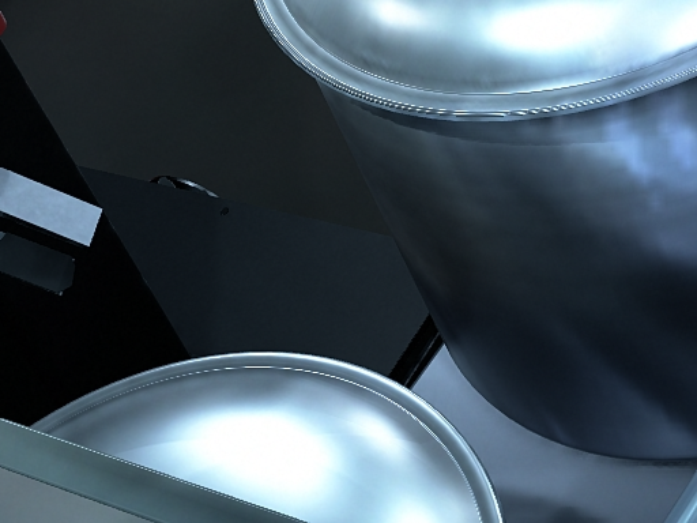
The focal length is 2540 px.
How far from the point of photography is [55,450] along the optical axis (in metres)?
0.636

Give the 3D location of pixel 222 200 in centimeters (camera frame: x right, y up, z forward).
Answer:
(-12.3, 5.9, 247.1)

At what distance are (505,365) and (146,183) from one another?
3.823 ft

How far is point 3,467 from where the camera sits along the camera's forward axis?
2.097 feet

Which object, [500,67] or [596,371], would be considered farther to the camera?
[596,371]

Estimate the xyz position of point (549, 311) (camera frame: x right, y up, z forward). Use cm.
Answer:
(10.6, -2.6, 133.4)

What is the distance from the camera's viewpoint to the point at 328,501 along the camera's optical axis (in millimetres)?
1176

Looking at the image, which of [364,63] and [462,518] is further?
[364,63]

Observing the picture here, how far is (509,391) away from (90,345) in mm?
789

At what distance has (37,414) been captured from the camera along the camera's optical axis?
219.6 cm

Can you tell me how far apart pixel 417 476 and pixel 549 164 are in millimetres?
172

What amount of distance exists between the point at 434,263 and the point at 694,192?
0.178 metres

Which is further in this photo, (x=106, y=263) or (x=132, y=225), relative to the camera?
(x=132, y=225)

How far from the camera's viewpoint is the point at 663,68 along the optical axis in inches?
46.83

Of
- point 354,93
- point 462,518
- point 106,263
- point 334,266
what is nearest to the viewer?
point 462,518

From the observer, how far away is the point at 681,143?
1226 mm

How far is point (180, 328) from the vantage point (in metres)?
2.370

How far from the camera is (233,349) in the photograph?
2.328m

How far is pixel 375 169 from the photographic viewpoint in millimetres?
1344

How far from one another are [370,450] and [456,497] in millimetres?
51

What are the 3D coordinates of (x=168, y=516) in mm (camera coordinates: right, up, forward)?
(-43, -61, 606)

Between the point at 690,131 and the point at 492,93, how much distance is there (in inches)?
3.84

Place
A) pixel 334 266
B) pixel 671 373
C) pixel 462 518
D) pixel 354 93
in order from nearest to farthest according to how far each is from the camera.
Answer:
pixel 462 518
pixel 354 93
pixel 671 373
pixel 334 266
